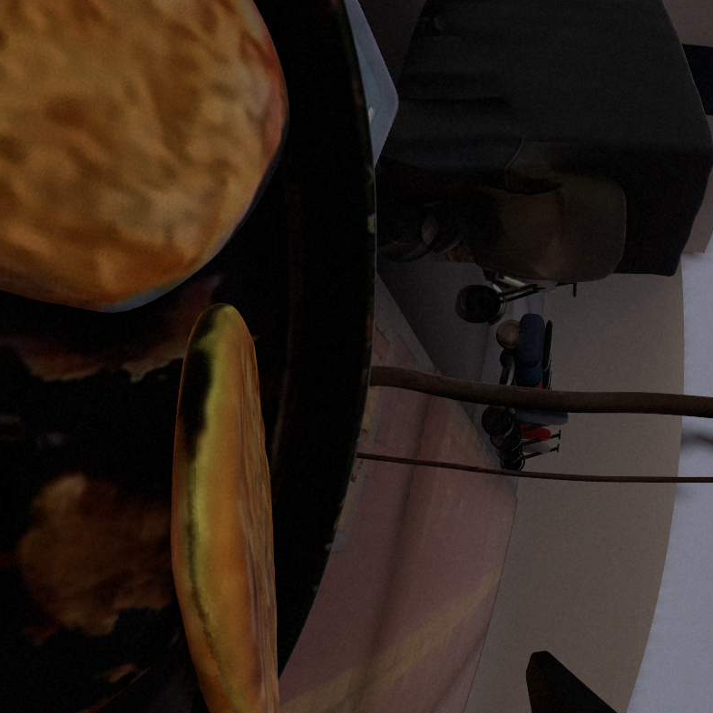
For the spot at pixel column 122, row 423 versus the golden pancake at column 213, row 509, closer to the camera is the golden pancake at column 213, row 509.
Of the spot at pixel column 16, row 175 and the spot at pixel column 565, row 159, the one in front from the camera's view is the spot at pixel column 16, row 175.
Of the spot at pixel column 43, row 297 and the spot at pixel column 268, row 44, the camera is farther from the spot at pixel column 268, row 44.
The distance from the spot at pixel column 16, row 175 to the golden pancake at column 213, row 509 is 11.8 centimetres.
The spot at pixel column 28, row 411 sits 15.1 centimetres from the camera.
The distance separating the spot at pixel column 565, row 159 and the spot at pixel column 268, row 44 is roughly 178.4 centimetres.
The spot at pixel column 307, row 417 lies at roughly 29.3 centimetres from the camera.
